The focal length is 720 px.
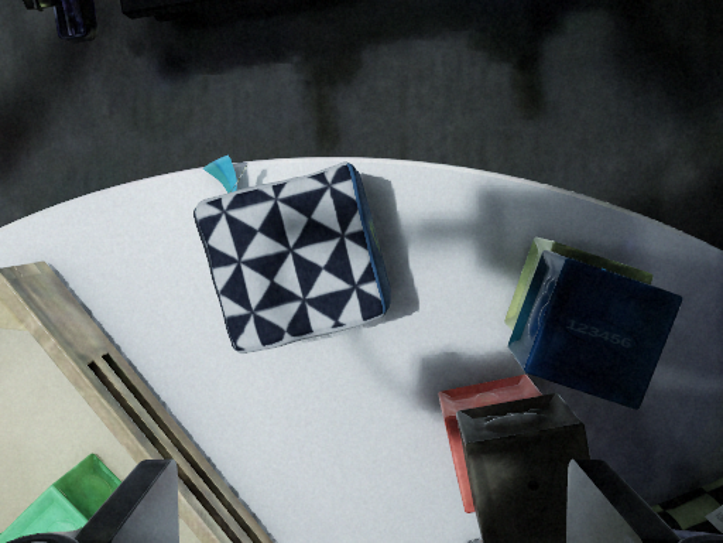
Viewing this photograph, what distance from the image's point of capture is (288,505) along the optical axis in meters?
0.439

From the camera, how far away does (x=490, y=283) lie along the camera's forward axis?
1.380 ft

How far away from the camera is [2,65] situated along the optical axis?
116.3 centimetres

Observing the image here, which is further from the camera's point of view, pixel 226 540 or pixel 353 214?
pixel 226 540

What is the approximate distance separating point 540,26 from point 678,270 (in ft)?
2.653

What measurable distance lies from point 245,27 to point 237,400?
0.853m

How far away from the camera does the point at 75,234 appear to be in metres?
0.429

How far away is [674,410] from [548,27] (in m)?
0.844

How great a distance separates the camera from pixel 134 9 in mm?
1031

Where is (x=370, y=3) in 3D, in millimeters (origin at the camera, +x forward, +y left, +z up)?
(1129, -14, 421)

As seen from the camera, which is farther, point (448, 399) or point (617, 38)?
point (617, 38)

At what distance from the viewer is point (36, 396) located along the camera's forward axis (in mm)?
436

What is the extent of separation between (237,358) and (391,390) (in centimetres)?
9.5

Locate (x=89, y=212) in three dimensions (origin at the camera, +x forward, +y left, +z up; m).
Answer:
(0.428, 0.162, 0.035)

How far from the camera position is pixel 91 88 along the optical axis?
116.0cm

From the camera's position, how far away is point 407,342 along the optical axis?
1.399 feet

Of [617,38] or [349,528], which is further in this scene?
[617,38]

